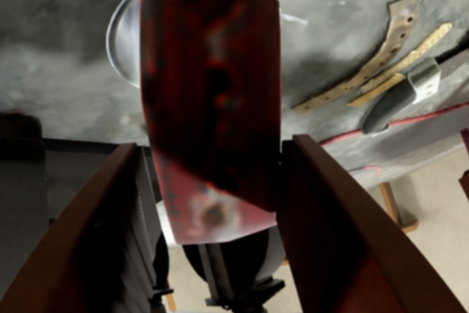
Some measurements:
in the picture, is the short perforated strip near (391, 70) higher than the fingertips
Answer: Yes.
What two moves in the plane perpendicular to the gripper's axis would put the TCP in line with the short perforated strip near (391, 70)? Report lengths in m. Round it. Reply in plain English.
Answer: The sideways and vertical offset from the gripper's axis to the short perforated strip near (391, 70) is 0.20 m right and 0.02 m up.
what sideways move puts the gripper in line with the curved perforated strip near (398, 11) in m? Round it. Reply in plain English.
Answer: With respect to the gripper tips, the lateral displacement of the curved perforated strip near (398, 11) is 0.15 m right.
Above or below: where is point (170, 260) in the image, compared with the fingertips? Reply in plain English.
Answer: Point (170, 260) appears below the fingertips in the image.
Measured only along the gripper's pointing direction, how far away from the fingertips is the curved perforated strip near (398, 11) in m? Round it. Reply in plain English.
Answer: In the gripper's forward direction, the gap from the tips to the curved perforated strip near (398, 11) measures 0.13 m.
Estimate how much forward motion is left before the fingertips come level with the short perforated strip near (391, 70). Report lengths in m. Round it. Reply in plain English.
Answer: The approach depth from the fingertips to the short perforated strip near (391, 70) is about 0.20 m.
